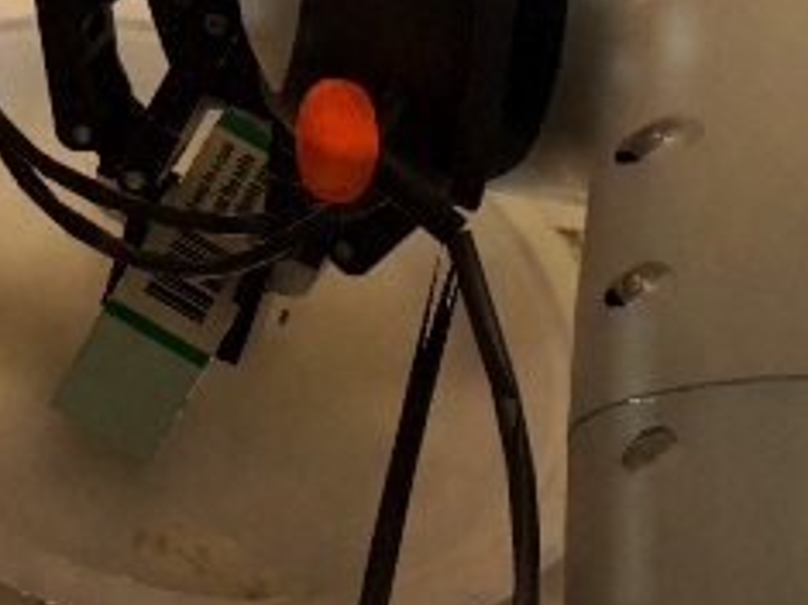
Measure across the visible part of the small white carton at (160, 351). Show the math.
True size ≈ 3.2 cm
Edges: (99, 316), (202, 376)
Apparent size = √((202 − 99)² + (376 − 316)²) = 119 px
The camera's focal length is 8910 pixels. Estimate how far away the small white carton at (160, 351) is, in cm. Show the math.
Distance = focal length × true size ÷ apparent size = 8910 × 3.2 ÷ 119 = 239.6 cm
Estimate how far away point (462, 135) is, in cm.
176.9
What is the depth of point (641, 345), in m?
1.693
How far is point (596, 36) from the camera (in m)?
1.757
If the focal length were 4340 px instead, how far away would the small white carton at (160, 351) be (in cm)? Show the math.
Distance = focal length × true size ÷ apparent size = 4340 × 3.2 ÷ 119 = 116.7 cm
